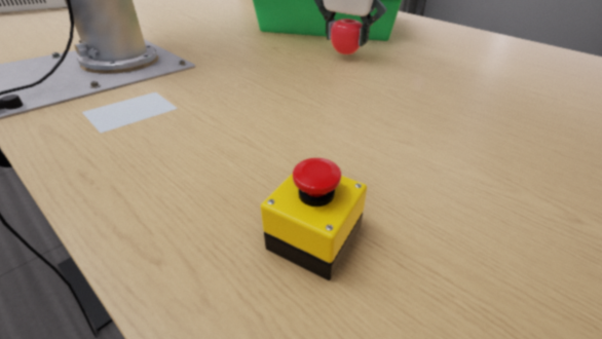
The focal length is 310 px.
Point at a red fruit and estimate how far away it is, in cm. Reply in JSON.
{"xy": [349, 32], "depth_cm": 65.3}
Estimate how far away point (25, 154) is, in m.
0.37
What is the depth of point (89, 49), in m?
0.54
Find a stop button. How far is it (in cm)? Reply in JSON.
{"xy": [306, 212], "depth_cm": 24.8}
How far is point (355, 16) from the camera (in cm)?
80.5
